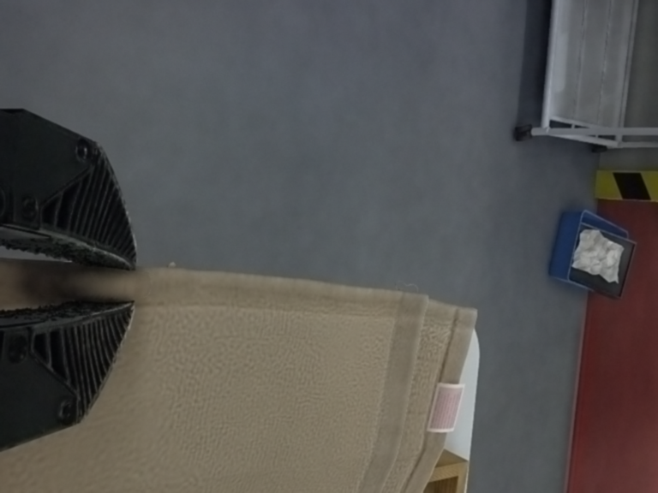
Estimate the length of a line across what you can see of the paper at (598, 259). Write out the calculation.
Real span ≈ 11.3 cm
Edge pixels: (594, 274), (605, 238)
Span in the image = √((605 − 594)² + (274 − 238)²) = 38 px
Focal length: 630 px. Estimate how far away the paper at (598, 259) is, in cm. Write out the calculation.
Depth = focal length × real span / span in the image = 630 × 11.3 / 38 = 187.3 cm
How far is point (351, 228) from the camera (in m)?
1.384
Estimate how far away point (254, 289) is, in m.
0.255
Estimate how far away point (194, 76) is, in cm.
112.3
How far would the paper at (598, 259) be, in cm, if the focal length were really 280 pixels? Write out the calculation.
Depth = focal length × real span / span in the image = 280 × 11.3 / 38 = 83.3 cm
